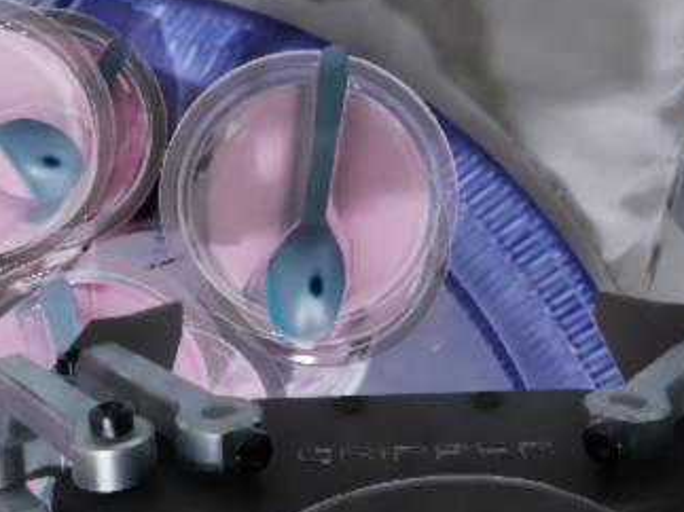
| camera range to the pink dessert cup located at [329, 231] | 25.7 centimeters |
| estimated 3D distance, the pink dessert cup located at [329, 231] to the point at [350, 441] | 13.1 centimeters |
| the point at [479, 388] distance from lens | 35.3 centimeters |
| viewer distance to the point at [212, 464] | 12.0 centimeters |
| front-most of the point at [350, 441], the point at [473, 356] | The point at [350, 441] |
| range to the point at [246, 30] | 33.6 centimeters |
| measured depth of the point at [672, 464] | 12.1 centimeters |
